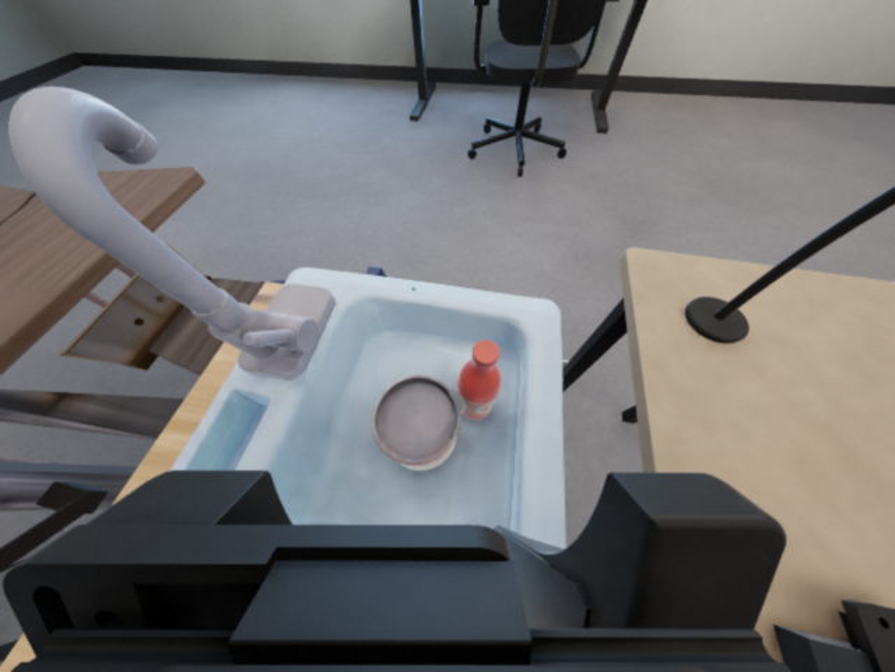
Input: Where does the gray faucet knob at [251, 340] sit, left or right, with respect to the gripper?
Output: That's left.
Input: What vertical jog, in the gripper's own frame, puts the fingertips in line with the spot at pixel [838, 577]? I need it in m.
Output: The gripper should go 0.131 m down.
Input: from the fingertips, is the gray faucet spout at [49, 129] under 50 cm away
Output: Yes
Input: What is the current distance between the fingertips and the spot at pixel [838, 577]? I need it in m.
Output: Distance is 0.372 m.
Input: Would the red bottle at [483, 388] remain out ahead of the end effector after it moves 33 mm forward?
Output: Yes
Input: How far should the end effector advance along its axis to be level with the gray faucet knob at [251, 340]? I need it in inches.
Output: Close to 1.4 in.
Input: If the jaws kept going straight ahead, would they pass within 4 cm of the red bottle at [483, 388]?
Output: No
